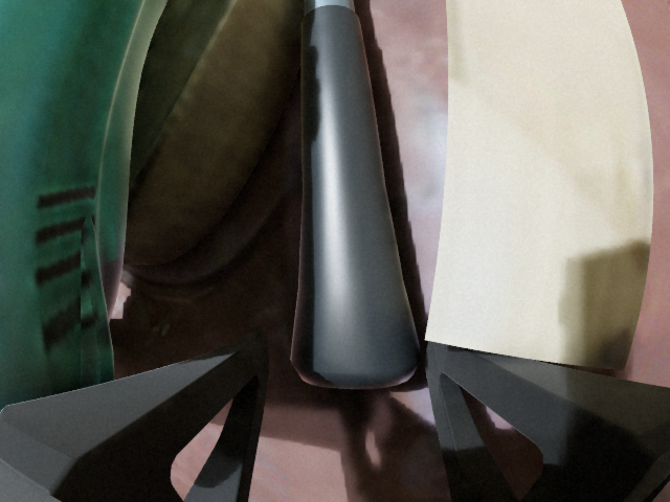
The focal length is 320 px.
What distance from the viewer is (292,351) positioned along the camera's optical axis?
95 mm

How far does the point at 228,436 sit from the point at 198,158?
0.090 meters

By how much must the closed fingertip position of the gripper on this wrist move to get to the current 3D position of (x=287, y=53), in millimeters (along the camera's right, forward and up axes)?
(-24, 22, 115)

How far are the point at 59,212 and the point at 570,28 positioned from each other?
0.106 m

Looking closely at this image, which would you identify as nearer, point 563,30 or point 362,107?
point 563,30

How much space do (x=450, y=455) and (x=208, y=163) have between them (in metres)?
0.123

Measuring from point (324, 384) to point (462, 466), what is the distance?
0.045 m

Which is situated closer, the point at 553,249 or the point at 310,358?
the point at 553,249

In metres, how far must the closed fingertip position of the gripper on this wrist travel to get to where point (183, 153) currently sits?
0.085

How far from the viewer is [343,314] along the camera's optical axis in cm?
8.4

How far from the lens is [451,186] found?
5.8cm

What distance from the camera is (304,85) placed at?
0.323 ft

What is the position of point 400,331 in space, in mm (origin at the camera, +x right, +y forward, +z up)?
(18, 84, -22)

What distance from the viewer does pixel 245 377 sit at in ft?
0.228

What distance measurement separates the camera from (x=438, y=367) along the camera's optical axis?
82 millimetres

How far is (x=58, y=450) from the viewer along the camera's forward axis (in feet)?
0.059

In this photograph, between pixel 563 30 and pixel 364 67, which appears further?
pixel 364 67

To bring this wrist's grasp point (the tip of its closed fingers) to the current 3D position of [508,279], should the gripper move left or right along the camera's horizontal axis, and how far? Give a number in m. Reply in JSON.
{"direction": "right", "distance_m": 0.029}

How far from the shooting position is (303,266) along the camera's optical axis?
0.094 m

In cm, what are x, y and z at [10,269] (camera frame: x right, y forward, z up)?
(-4.9, 2.9, -0.3)

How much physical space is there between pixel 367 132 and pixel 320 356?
68 mm

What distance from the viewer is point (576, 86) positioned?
46 mm

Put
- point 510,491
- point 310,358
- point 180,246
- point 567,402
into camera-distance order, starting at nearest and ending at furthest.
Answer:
point 567,402
point 510,491
point 310,358
point 180,246

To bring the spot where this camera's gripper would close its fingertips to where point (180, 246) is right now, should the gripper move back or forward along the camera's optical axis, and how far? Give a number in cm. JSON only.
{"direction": "forward", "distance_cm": 3.9}

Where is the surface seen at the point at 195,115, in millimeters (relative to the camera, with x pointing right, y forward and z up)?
(-46, 90, 45)

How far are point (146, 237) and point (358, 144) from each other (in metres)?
0.089

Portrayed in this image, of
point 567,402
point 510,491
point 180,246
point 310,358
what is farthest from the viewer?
point 180,246
